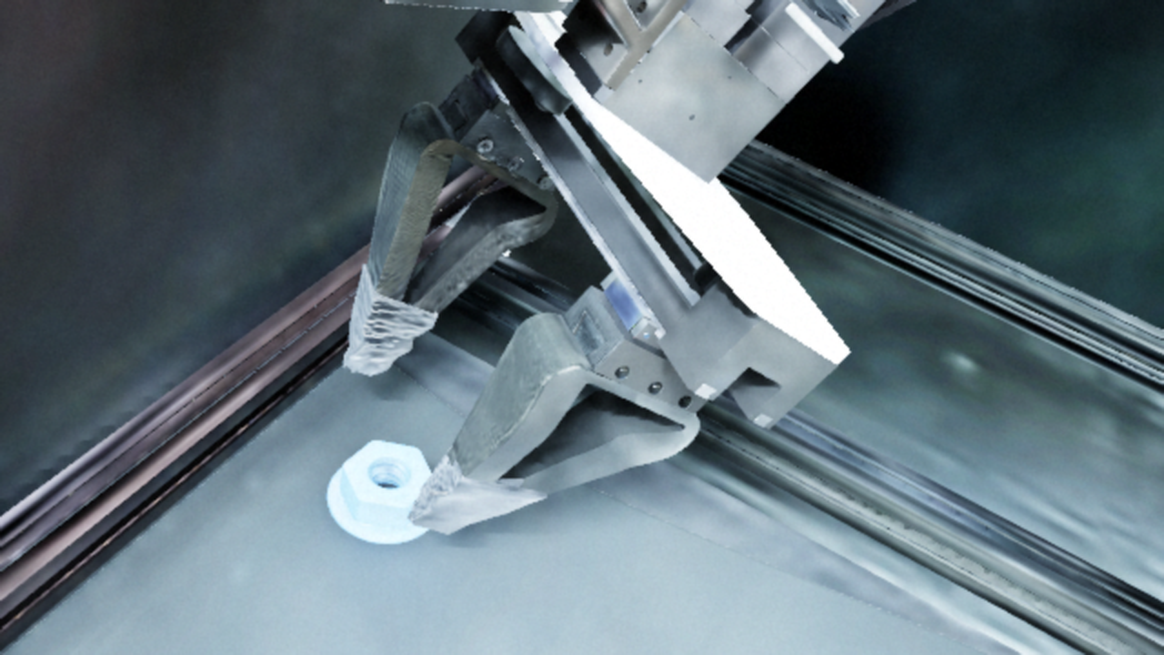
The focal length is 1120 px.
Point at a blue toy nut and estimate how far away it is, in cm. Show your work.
Pixel: (373, 521)
Opposite edges: (375, 543), (381, 441)
Apparent size = √((381 - 375)² + (543 - 441)²) = 102 px
Physical size ≈ 3.2 cm
Depth = focal length · physical size / apparent size = 1120 · 3.2 / 102 = 35.1 cm
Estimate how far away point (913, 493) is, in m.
0.380
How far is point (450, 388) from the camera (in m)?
0.388
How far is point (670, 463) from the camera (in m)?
0.386
